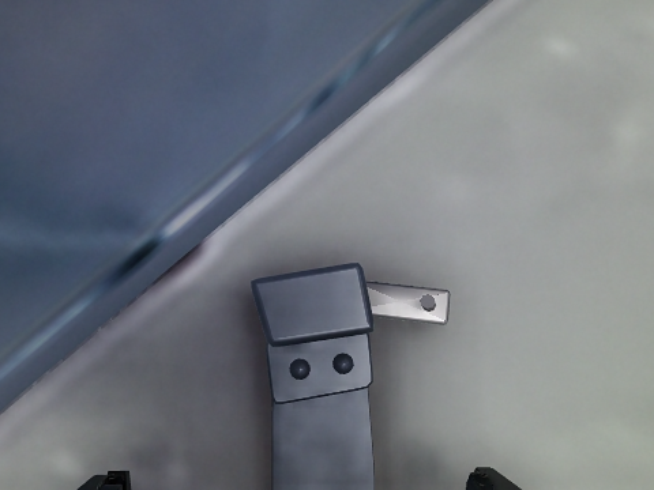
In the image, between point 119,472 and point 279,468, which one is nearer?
point 119,472

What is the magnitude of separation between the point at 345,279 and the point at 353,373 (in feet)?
0.058

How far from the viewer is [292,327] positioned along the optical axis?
0.122 metres

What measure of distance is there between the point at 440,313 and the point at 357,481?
0.114 feet

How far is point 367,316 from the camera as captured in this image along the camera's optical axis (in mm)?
123

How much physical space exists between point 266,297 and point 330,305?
0.012m

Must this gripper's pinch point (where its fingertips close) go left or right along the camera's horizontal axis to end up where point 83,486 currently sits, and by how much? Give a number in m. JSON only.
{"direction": "left", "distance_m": 0.030}

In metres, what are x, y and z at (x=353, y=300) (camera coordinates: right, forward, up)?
(0.005, 0.123, -0.010)

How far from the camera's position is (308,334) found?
122 millimetres

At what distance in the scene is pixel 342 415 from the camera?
121mm

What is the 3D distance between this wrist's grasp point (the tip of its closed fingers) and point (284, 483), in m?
0.022

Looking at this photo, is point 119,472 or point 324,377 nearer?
point 119,472

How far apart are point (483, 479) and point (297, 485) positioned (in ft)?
0.131

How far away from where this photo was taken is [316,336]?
0.400 ft

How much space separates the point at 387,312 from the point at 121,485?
5.8 centimetres

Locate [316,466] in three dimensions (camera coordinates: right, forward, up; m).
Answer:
(-0.002, 0.119, -0.041)

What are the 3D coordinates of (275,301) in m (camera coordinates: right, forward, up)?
(-0.010, 0.123, -0.011)

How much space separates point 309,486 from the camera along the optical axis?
11.8 centimetres

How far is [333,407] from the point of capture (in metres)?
0.121

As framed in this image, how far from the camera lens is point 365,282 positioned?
4.91 inches

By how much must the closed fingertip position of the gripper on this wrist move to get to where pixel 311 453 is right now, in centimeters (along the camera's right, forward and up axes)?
(0.2, 2.2, 0.1)

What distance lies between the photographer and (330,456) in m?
0.120
